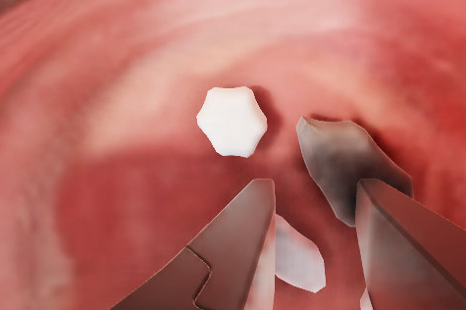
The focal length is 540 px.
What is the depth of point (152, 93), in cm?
11.2
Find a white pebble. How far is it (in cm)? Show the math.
Location: (227, 132)
Opposite edges: (197, 122), (266, 122)
Size in pixels = 266 - 197 = 69 px
Actual size: about 1.4 cm
Depth = focal length * actual size / size in pixels = 540 * 1.4 / 69 = 11.0 cm
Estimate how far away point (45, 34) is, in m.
0.086
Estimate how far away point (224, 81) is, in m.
0.113
